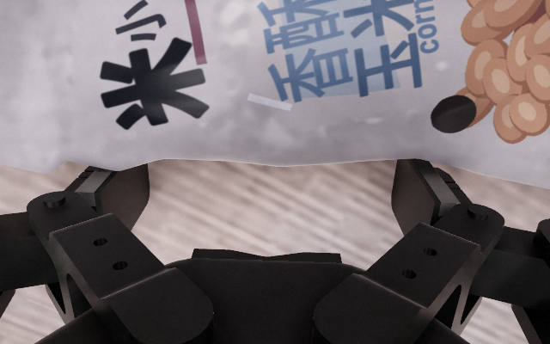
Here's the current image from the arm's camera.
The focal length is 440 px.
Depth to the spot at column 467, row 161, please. 11.9cm
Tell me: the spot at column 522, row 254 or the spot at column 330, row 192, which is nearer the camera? the spot at column 522, row 254
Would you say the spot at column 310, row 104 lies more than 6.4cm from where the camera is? yep
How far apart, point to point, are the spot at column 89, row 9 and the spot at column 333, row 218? 10.1cm
